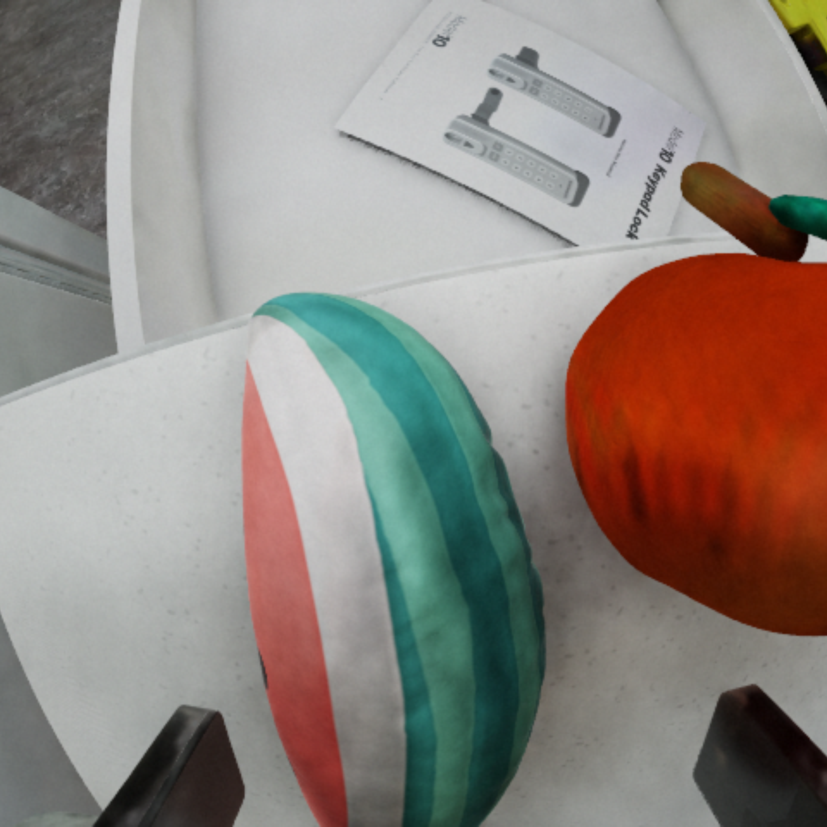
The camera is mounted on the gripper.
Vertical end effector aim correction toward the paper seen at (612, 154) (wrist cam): up
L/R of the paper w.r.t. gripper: right
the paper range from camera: 26.3 cm
